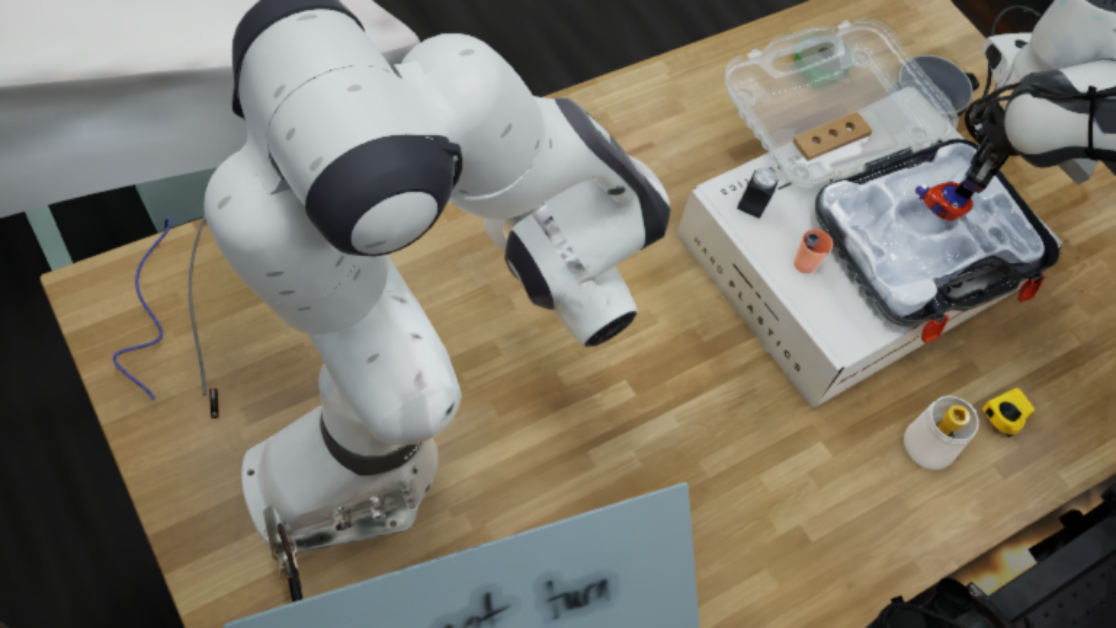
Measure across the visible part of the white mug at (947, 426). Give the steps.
Real size ≈ 10.5 cm
Endpoints: (914, 460), (970, 404)
Apparent size = √((970 - 914)² + (460 - 404)²) = 79 px
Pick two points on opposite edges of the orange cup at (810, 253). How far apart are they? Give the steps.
Real size ≈ 6.2 cm
Endpoints: (801, 273), (822, 231)
Apparent size = √((822 - 801)² + (273 - 231)²) = 47 px
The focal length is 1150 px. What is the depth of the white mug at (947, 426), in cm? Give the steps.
Distance = focal length × real size / apparent size = 1150 × 10.5 / 79 = 152.8 cm
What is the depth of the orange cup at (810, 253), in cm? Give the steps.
Distance = focal length × real size / apparent size = 1150 × 6.2 / 47 = 151.7 cm
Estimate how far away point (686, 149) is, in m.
1.76
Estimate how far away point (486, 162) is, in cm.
91.2
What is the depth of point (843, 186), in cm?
155.0
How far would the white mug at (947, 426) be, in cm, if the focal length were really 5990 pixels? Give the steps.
Distance = focal length × real size / apparent size = 5990 × 10.5 / 79 = 796.1 cm
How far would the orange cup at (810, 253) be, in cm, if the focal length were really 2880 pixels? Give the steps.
Distance = focal length × real size / apparent size = 2880 × 6.2 / 47 = 379.9 cm
